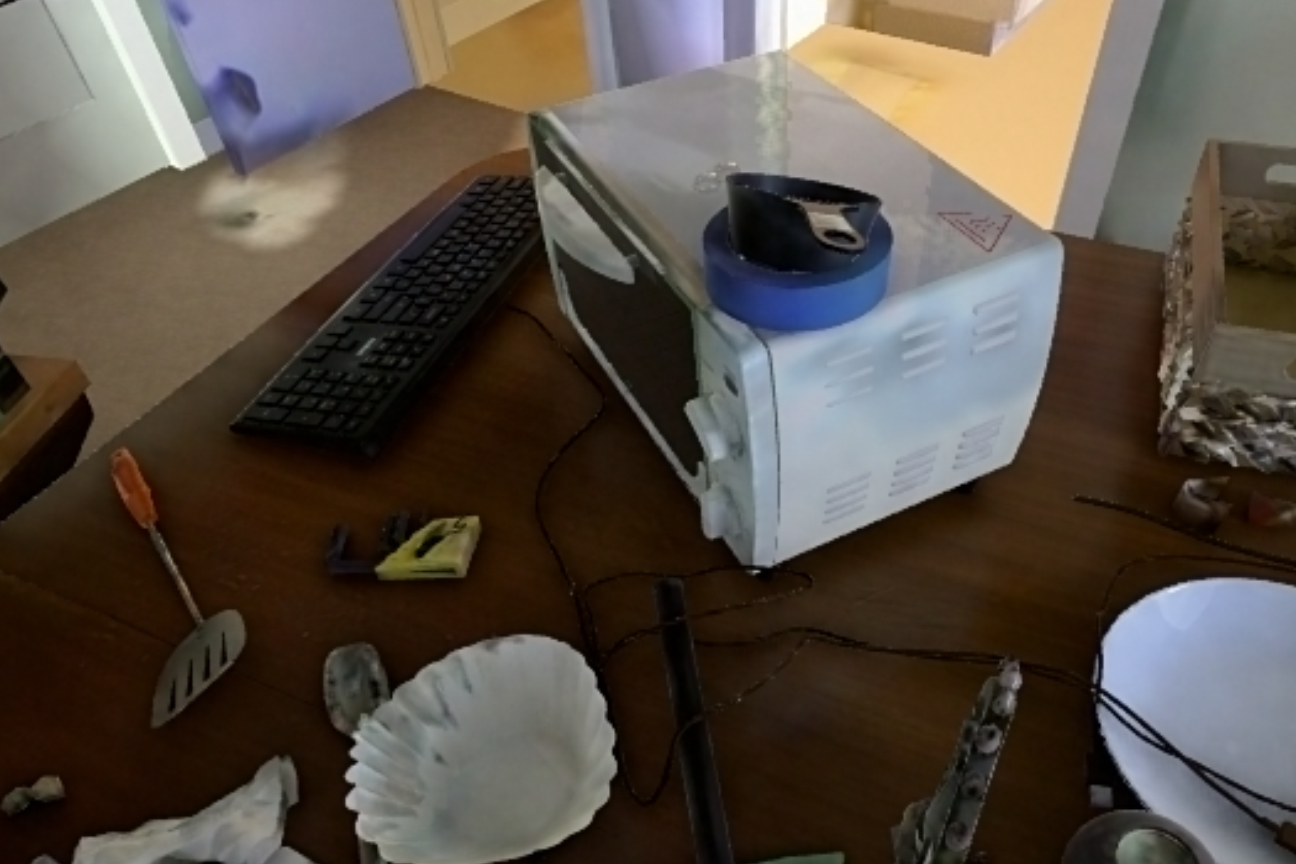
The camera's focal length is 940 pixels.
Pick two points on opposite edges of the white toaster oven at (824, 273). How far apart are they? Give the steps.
Physical span ~ 32.8 cm
Opposite edges: (597, 361), (1006, 203)
Span in pixels = sqrt((1006 - 597)**2 + (361 - 203)**2) = 438 px
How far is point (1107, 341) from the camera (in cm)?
83.6
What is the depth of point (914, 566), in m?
0.67
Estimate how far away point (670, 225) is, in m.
0.59
